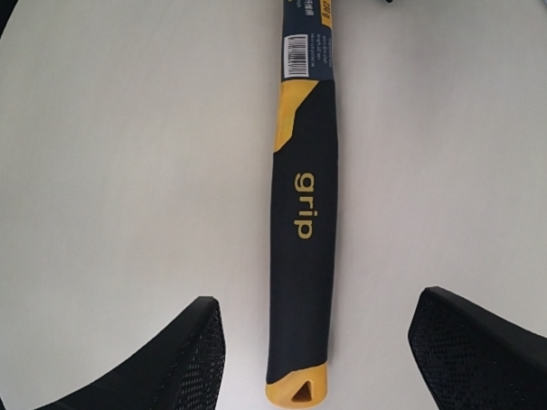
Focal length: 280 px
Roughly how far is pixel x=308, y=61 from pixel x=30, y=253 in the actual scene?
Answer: ~215 mm
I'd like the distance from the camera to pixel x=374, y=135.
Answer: ~133 mm
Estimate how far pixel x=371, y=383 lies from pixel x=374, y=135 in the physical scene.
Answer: ~156 mm
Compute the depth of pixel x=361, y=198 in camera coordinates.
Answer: ~137 mm
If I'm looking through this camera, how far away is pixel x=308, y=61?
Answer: ~109 mm
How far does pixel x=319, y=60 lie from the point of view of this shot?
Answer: ~109 mm
